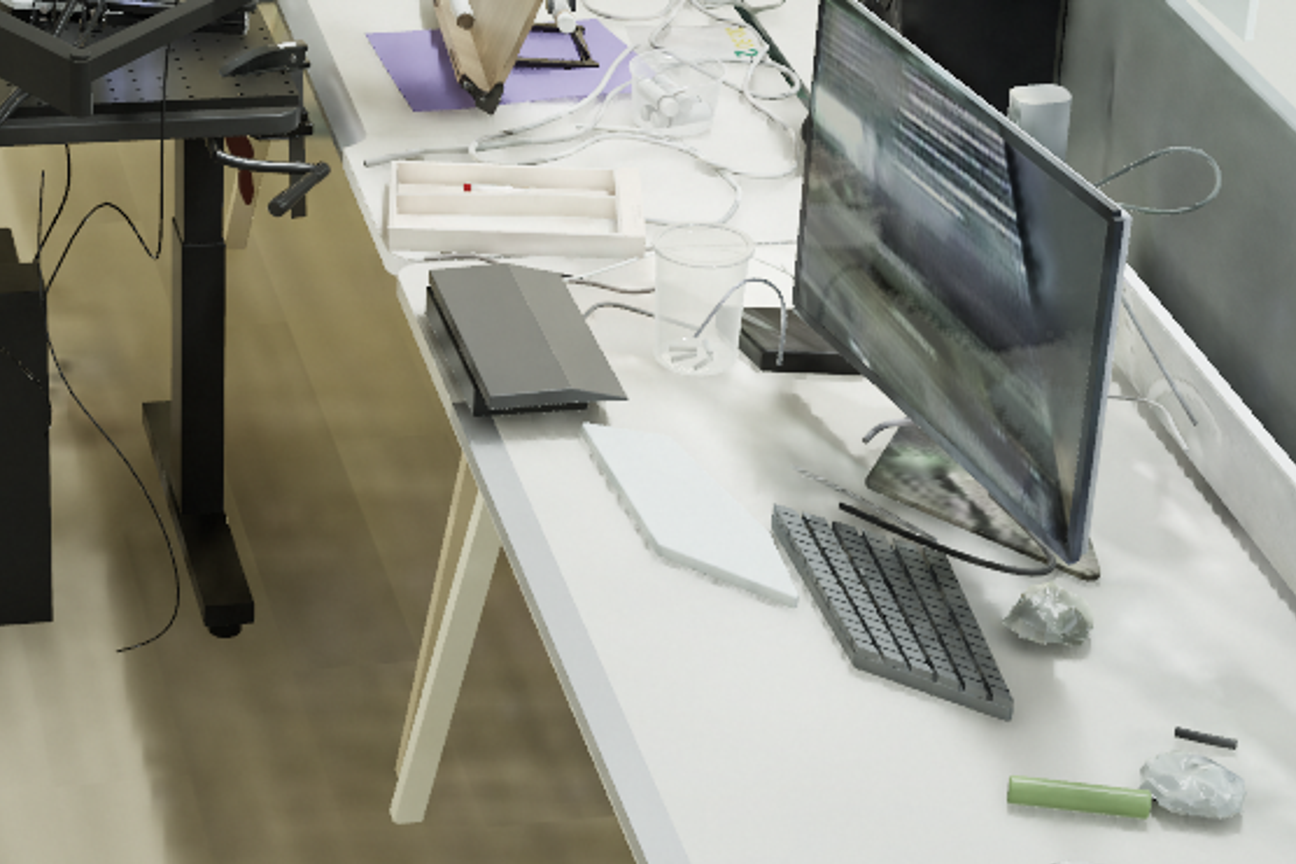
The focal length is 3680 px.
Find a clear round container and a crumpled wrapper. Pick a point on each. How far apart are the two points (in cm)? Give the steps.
Clear round container: pixel (665, 112), depth ≈ 445.7 cm
Crumpled wrapper: pixel (1052, 613), depth ≈ 344.2 cm
Offset across the image ≈ 65.8 cm
Depth offset = 445.7 - 344.2 = 101.5 cm
Straight-line distance = sqrt(offset across the image^2 + depth offset^2) = sqrt(65.8^2 + 101.5^2) = 121.0 cm
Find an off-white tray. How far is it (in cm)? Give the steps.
Location: (567, 199)
Opposite edges: (389, 205), (643, 214)
Size in pixels = sqrt((643 - 389)^2 + (214 - 205)^2) = 254 px
Actual size ≈ 29.3 cm
Depth = focal length * actual size / size in pixels = 3680 * 29.3 / 254 = 424.5 cm
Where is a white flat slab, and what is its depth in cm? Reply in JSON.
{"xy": [660, 508], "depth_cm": 362.3}
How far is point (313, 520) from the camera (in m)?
5.064
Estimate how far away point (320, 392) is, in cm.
540.3
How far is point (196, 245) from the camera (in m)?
4.750
